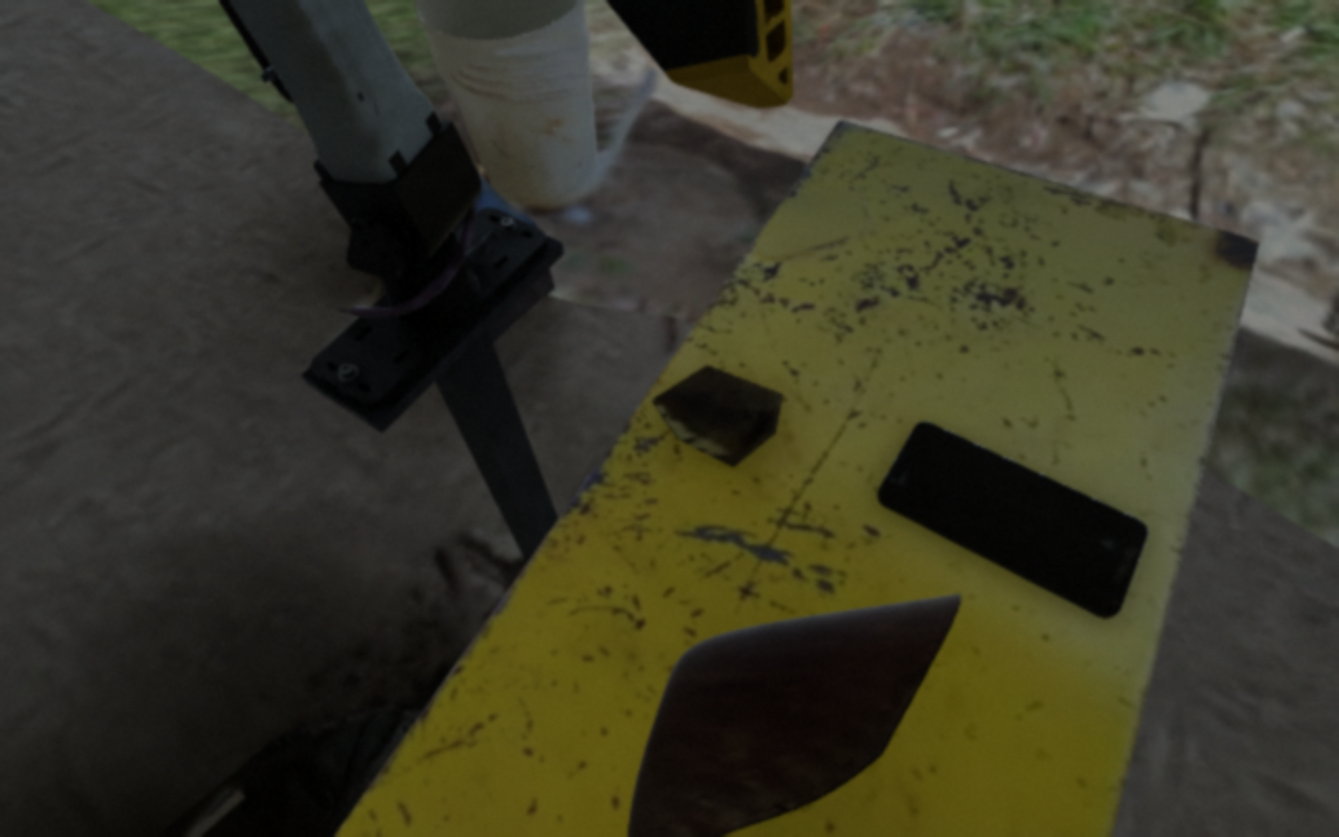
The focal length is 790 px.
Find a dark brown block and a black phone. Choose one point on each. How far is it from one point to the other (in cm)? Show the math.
Dark brown block: pixel (716, 413), depth: about 51.0 cm
Black phone: pixel (1070, 526), depth: about 48.0 cm
Offset in the image plane: about 22.5 cm
Depth offset = 51.0 - 48.0 = 3.0 cm
Distance = sqrt(offset in the image plane^2 + depth offset^2) = sqrt(22.5^2 + 3.0^2) = 22.7 cm
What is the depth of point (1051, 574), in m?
0.464
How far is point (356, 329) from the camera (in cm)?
59.0
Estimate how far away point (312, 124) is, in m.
0.452
